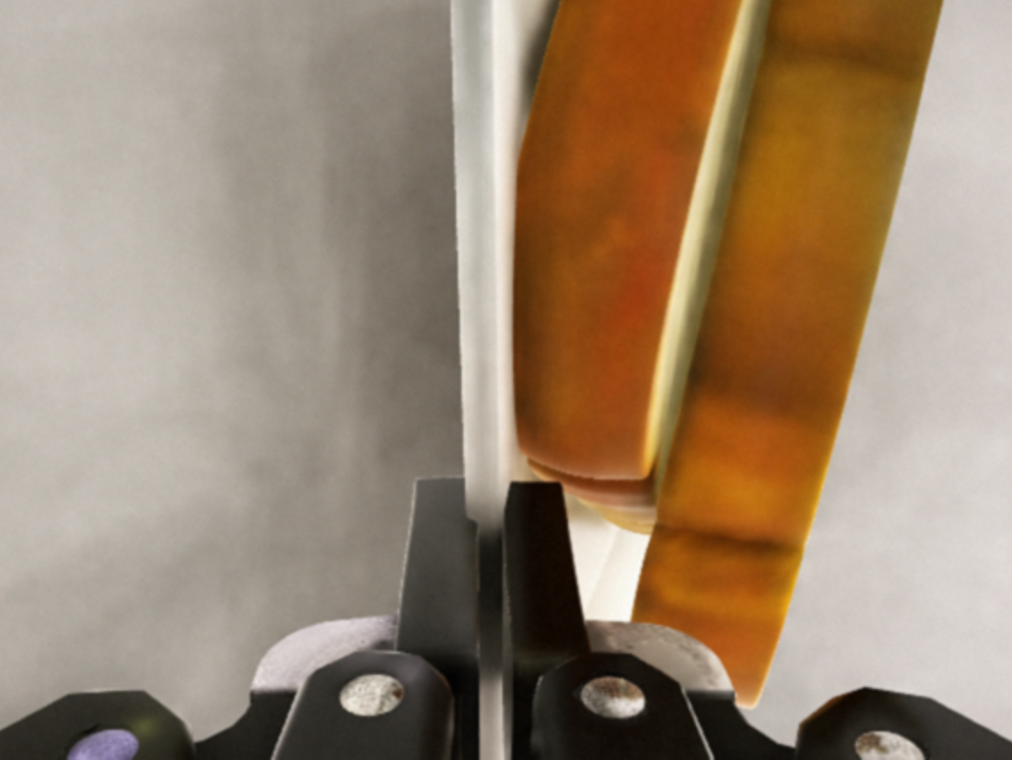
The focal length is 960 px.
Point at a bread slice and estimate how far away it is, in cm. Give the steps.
Location: (783, 219)
Opposite edges: (712, 276), (867, 311)
Size in the image = √((867 - 712)² + (311 - 276)²) = 159 px
True size ≈ 2.0 cm
Distance from the camera = focal length × true size / size in the image = 960 × 2.0 / 159 = 12.1 cm
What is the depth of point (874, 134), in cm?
11.8
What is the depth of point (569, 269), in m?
0.106
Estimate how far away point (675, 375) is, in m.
0.131
